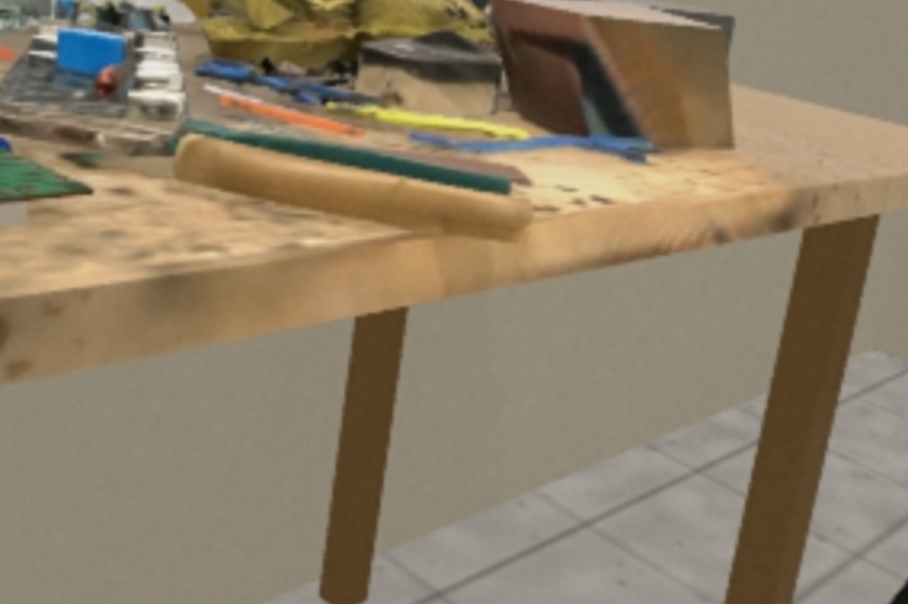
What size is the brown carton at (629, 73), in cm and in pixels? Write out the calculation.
Physical size ≈ 12.2 cm
Opposite edges: (502, 66), (728, 80)
Size in pixels = √((728 − 502)² + (80 − 66)²) = 226 px
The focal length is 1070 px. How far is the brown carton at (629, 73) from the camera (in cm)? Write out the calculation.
Distance = focal length × physical size / size in pixels = 1070 × 12.2 / 226 = 57.8 cm
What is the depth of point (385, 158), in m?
0.388
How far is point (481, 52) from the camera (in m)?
0.594
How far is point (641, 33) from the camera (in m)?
0.517
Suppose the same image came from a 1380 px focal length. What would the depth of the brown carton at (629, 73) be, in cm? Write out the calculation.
Distance = focal length × physical size / size in pixels = 1380 × 12.2 / 226 = 74.5 cm
